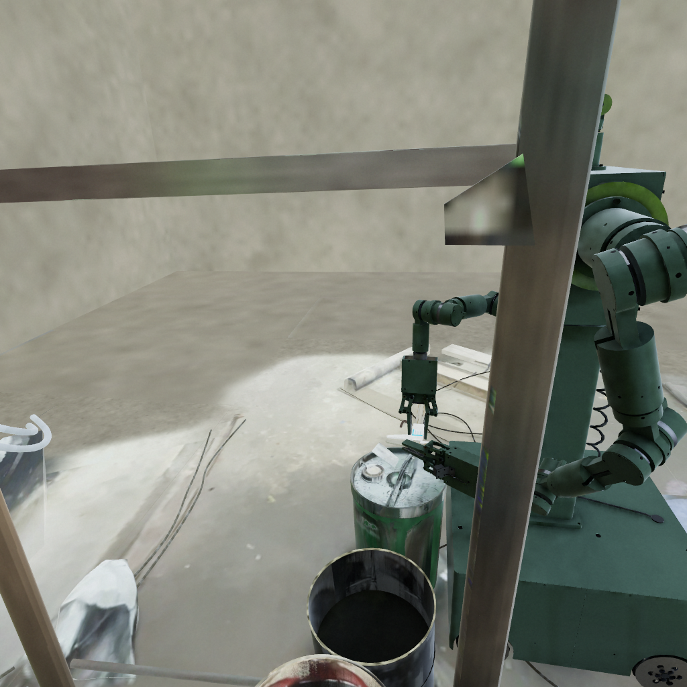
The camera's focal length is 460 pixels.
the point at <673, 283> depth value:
0.59 meters
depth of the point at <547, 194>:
0.51 meters
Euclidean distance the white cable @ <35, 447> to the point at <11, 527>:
0.39 meters
